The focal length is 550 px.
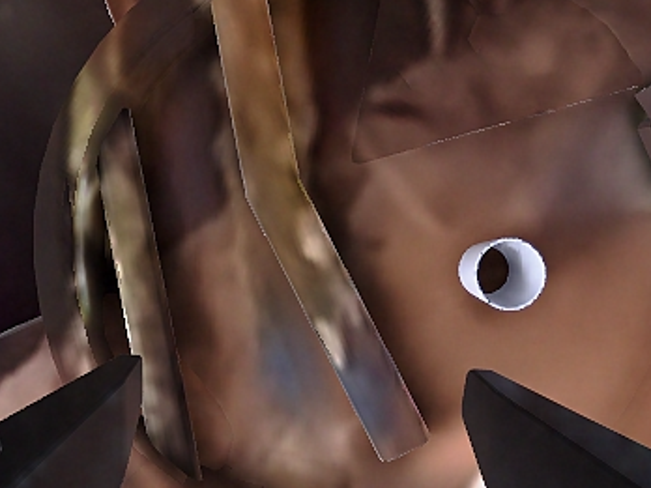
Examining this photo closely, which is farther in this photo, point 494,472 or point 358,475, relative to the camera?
point 358,475

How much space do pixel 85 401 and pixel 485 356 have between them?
0.14m

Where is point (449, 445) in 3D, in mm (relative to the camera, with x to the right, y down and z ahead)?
(40, 66, 191)

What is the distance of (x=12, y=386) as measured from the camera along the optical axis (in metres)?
0.17

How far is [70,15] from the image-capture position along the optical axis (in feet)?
0.71

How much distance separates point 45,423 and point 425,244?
0.454 ft

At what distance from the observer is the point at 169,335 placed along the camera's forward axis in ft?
0.56

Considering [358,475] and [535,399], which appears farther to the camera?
[358,475]

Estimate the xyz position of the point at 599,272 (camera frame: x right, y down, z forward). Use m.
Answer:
(0.091, 0.009, 0.199)

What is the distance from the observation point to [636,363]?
0.20m

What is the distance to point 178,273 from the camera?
0.18m

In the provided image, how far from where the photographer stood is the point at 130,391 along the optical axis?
0.09 meters

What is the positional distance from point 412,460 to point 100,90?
0.510 feet

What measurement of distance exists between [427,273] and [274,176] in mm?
61

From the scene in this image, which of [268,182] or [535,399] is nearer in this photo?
[535,399]

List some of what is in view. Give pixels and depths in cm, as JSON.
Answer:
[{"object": "small white hollow cylinder", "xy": [524, 268], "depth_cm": 18.4}, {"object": "bent flat stick", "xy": [242, 19], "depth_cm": 16.7}, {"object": "long thin stick", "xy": [150, 292], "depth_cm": 16.8}]

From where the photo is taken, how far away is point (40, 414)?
73 mm

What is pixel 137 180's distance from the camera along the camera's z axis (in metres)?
0.17
